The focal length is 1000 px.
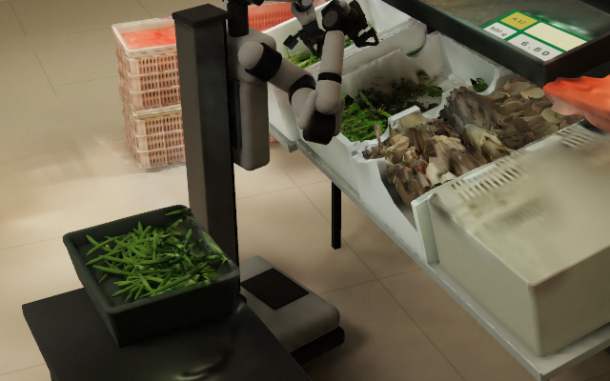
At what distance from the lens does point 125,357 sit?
2435mm

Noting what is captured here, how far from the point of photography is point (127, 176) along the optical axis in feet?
14.884

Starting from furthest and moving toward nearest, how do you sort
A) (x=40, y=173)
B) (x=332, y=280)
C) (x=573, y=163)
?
(x=40, y=173)
(x=332, y=280)
(x=573, y=163)

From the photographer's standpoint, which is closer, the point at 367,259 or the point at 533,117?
the point at 533,117

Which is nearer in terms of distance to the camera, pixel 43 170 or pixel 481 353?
pixel 481 353

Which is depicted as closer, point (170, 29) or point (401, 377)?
point (401, 377)

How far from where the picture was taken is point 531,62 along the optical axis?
8.637ft

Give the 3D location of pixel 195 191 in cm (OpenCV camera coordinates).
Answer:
(-32.9, 0.4, 300.5)

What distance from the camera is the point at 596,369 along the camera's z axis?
130.29 inches

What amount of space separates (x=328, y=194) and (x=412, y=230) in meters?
1.725

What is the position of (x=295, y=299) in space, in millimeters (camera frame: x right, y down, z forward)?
(-30, 364, 3329)

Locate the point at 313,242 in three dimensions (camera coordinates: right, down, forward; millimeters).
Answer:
(33, 210, 4024)

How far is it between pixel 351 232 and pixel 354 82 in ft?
3.141

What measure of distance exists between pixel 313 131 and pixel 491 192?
1.596ft

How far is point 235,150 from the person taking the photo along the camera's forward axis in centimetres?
301.0

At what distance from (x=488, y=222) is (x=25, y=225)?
240.9 cm

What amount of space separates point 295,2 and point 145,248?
3.929 ft

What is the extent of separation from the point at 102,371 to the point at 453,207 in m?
0.940

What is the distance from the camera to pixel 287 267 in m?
3.869

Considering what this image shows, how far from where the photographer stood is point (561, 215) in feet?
7.678

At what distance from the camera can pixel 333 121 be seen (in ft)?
8.591

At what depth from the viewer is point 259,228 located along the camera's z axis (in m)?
4.127

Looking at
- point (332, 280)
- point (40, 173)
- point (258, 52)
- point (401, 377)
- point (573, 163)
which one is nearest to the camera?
point (573, 163)
